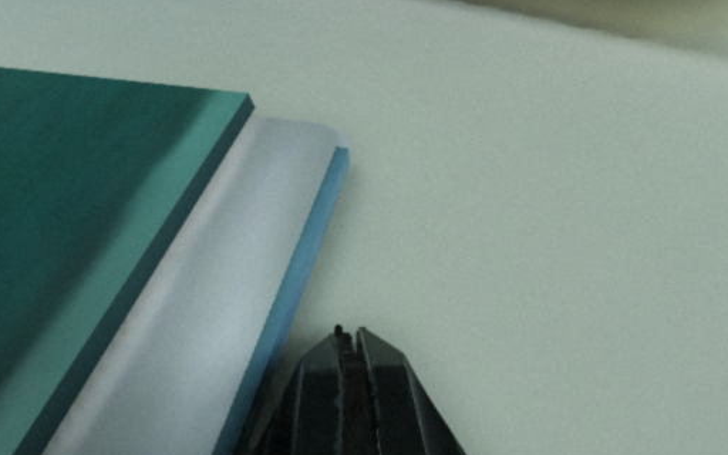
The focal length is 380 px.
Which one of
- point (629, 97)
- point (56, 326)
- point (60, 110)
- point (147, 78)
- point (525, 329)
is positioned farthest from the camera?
point (147, 78)

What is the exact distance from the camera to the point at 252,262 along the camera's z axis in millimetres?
98

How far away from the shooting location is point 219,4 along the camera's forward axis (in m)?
0.213

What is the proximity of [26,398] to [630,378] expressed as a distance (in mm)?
132

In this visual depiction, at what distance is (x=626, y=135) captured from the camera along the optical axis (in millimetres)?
140

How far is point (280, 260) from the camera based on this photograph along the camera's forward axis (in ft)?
0.322

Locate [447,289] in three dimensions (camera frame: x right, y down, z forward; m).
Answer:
(0.022, 0.017, 0.109)

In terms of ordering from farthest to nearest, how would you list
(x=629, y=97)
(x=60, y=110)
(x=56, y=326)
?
(x=629, y=97) → (x=60, y=110) → (x=56, y=326)

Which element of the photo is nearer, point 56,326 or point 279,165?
point 56,326

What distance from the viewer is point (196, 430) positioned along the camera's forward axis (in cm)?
7.6

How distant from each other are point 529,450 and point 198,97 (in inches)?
5.45

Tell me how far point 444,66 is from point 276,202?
0.105 m

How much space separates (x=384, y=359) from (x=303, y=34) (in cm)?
17.2

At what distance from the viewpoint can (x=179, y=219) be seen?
0.103 metres

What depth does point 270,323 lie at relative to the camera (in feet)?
0.294

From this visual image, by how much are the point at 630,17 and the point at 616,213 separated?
0.387 feet

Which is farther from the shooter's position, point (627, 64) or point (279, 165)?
point (627, 64)

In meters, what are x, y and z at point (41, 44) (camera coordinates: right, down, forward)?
(-0.180, -0.102, 0.199)

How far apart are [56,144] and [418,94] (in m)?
0.132

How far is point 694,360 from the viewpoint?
0.318ft

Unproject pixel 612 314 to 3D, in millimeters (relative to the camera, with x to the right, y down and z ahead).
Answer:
(63, 22, 104)

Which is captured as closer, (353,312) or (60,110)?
(353,312)

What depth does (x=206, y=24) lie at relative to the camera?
0.659ft
